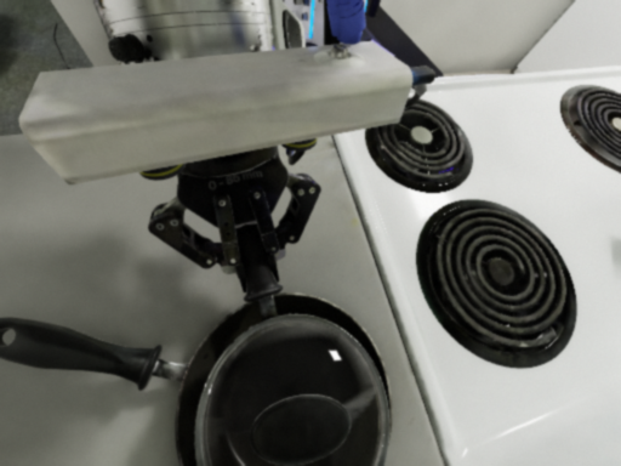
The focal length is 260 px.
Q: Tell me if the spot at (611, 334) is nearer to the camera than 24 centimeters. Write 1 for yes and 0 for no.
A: 0
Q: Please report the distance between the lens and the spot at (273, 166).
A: roughly 20 centimeters
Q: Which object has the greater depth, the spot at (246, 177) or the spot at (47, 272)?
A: the spot at (47, 272)
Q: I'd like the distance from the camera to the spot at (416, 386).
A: roughly 30 centimeters
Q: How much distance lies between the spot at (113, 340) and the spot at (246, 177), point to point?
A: roughly 24 centimeters
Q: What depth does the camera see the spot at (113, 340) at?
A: roughly 28 centimeters
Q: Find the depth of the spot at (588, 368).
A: roughly 34 centimeters
